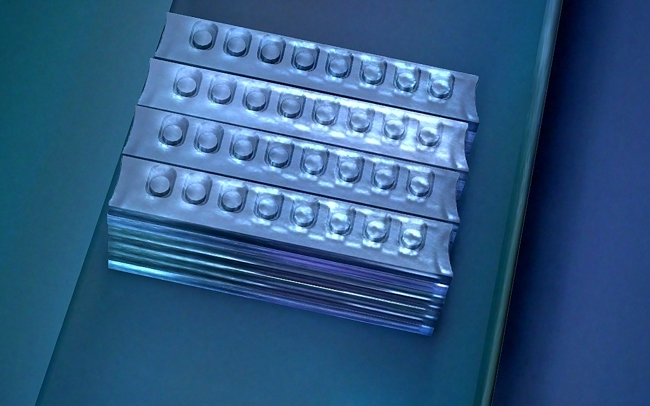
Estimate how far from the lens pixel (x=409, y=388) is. Pixel (x=409, y=388) sits about 923 mm away.
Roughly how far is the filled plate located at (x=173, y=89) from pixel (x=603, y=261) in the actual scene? About 1072 mm, straight-line.
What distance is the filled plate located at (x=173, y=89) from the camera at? Around 926 mm.
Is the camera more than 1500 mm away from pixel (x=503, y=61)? No.
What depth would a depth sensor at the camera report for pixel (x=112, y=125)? Maybe 993 mm.
